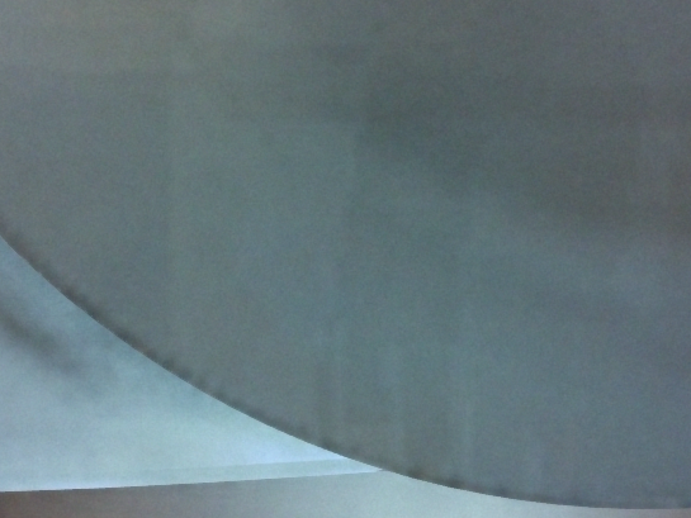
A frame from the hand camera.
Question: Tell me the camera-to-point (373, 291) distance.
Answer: Approx. 6.5 cm.

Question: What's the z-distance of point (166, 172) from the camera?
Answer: Approx. 6.0 cm.

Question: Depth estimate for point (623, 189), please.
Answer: Approx. 6.2 cm.

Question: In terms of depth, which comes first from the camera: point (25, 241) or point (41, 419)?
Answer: Point (25, 241).

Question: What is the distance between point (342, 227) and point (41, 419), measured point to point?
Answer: Approx. 4.5 cm.

